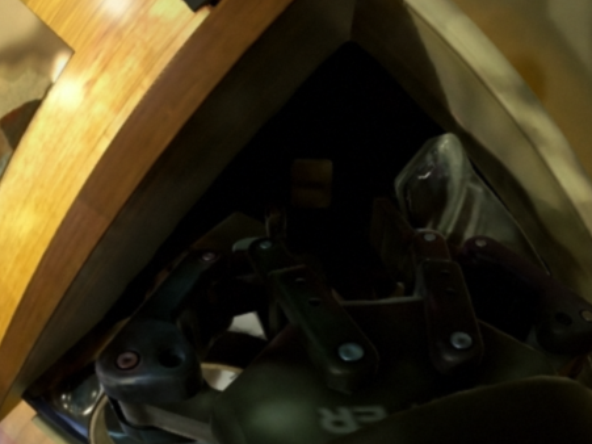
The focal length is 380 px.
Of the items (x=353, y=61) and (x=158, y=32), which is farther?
(x=158, y=32)

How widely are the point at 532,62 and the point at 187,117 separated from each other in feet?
0.77

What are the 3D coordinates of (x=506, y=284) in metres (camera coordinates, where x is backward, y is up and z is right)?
(-0.120, -0.021, 0.075)

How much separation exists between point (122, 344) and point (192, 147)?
7.0 cm

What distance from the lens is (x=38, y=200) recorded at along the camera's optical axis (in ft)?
3.79

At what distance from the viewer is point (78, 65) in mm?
1017

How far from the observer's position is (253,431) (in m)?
0.06

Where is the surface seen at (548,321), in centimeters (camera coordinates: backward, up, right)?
(-8.6, -2.6, 6.9)

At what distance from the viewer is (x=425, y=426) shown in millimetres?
38

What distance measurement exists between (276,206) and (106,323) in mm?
207

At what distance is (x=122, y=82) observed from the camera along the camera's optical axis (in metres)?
1.02

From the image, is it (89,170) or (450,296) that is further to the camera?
(89,170)

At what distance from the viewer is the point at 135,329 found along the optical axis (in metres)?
0.08

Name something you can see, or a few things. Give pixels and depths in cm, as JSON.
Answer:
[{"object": "small block", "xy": [314, 180], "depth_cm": 20.7}]

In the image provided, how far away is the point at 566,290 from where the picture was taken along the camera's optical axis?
96 millimetres

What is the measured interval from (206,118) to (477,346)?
95mm

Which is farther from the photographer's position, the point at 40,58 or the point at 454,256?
the point at 40,58

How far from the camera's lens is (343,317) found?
0.274ft
